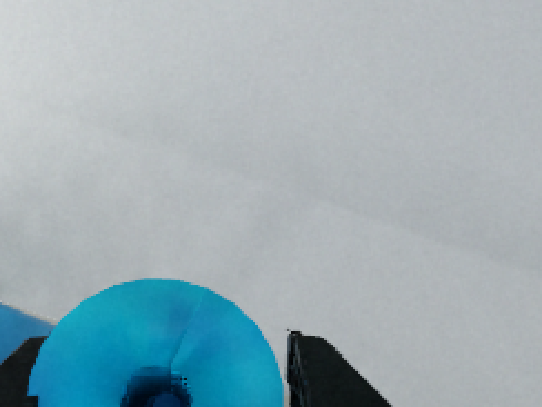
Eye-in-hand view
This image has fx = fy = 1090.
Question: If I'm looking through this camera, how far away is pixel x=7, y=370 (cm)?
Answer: 9.1 cm

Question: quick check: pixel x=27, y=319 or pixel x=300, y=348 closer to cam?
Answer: pixel x=300, y=348

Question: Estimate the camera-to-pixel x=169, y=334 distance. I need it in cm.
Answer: 9.0 cm

